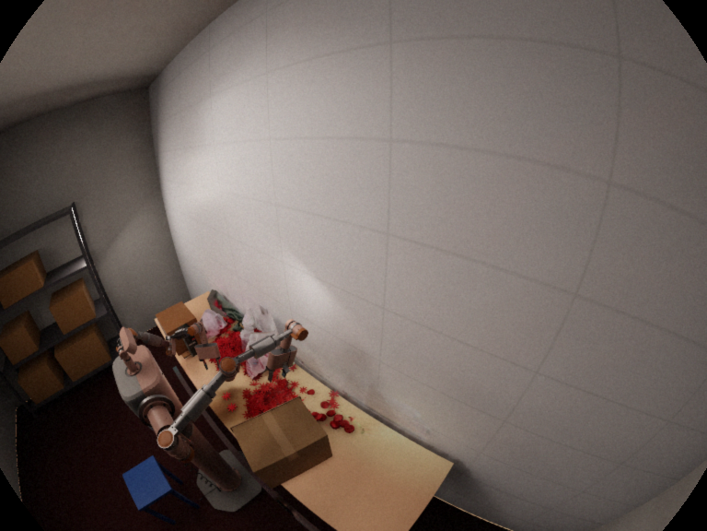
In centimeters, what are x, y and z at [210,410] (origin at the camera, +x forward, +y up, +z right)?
(205.0, -129.5, -127.8)

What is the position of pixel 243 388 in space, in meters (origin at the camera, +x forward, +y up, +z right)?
(1.501, -0.745, -0.667)

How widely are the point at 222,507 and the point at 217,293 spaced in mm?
1727

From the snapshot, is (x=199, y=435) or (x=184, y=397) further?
(x=184, y=397)

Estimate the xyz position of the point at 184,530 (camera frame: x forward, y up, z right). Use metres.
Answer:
(1.060, -1.839, -1.174)

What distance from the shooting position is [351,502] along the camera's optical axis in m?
0.933

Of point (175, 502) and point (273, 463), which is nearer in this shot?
point (273, 463)

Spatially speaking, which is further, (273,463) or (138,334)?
(138,334)

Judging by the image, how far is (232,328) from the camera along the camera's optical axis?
1958mm

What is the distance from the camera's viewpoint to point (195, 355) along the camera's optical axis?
67.03 inches

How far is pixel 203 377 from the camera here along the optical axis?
154.3 cm

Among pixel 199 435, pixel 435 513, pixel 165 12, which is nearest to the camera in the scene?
pixel 165 12

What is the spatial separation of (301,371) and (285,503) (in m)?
0.906

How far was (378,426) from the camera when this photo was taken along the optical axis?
1.305m

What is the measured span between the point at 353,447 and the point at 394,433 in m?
0.226

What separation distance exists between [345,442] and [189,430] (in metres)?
0.816

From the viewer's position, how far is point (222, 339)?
5.867 feet

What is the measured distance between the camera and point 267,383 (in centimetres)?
150.3

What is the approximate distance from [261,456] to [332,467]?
395 mm

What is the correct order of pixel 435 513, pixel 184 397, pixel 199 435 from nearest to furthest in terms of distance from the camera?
pixel 199 435 → pixel 435 513 → pixel 184 397

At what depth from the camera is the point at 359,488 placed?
1.000 m

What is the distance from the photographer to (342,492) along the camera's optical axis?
97.9cm

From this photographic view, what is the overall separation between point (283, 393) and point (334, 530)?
1051 millimetres
